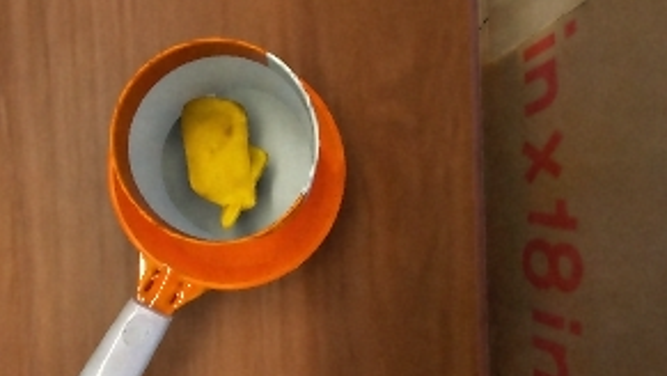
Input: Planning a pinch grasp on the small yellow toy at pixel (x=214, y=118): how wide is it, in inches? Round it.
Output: 1 in
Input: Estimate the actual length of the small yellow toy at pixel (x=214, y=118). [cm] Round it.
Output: 4 cm
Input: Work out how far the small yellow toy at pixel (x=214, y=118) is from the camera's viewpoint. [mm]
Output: 181 mm
